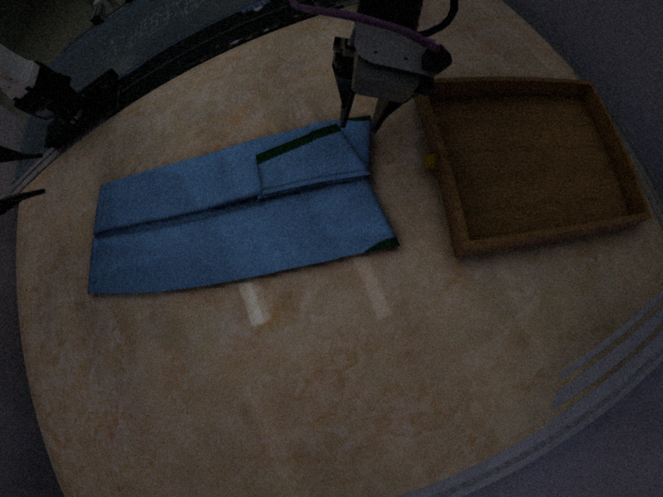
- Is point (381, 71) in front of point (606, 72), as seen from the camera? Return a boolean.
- True
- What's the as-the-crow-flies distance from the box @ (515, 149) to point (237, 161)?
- Around 36.1 centimeters
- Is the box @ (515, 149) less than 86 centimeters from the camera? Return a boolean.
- True
